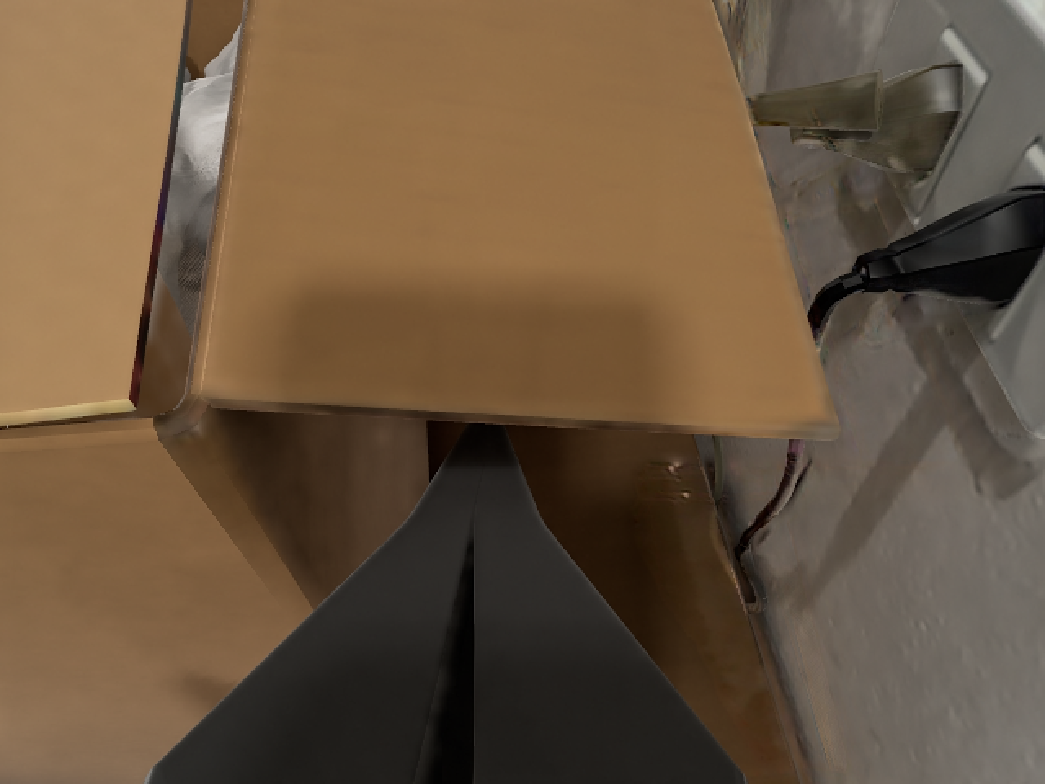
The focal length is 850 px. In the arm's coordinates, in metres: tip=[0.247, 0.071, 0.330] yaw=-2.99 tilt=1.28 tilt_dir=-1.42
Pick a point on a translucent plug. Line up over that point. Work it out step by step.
Translucent plug: at (911, 126)
Going straight down, the gripper lands at: (512, 761)
Offset right in the picture: about 0.101 m
Offset up in the picture: about 0.103 m
Picture right, in the arm's axes = (cos(yaw), sin(yaw)) = (cos(-2.99), sin(-2.99)) = (-0.989, -0.151)
Picture up, in the arm's axes = (-sin(yaw), cos(yaw)) = (0.151, -0.989)
Move = offset right * picture right + offset up * picture up = 0.101 * (-0.989, -0.151) + 0.103 * (0.151, -0.989) = (-0.084, -0.117) m
Target = tip + move = (0.247, 0.071) + (-0.084, -0.117) = (0.163, -0.046) m
Length of the move = sqrt((-0.084)^2 + (-0.117)^2) = 0.144 m
Lined up before the move (within 0.02 m)? 0.144 >= 0.02, so no
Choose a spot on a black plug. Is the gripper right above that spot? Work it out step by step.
Black plug: at (1013, 231)
Going straight down, the gripper lands at: (512, 761)
Offset right in the picture: about 0.108 m
Offset up in the picture: about 0.060 m
Picture right, in the arm's axes = (cos(yaw), sin(yaw)) = (cos(-2.99), sin(-2.99)) = (-0.989, -0.151)
Picture up, in the arm's axes = (-sin(yaw), cos(yaw)) = (0.151, -0.989)
Move = offset right * picture right + offset up * picture up = 0.108 * (-0.989, -0.151) + 0.060 * (0.151, -0.989) = (-0.098, -0.076) m
Target = tip + move = (0.247, 0.071) + (-0.098, -0.076) = (0.149, -0.005) m
Length of the move = sqrt((-0.098)^2 + (-0.076)^2) = 0.124 m
Lined up (within 0.02 m)? 0.124 >= 0.02, so no
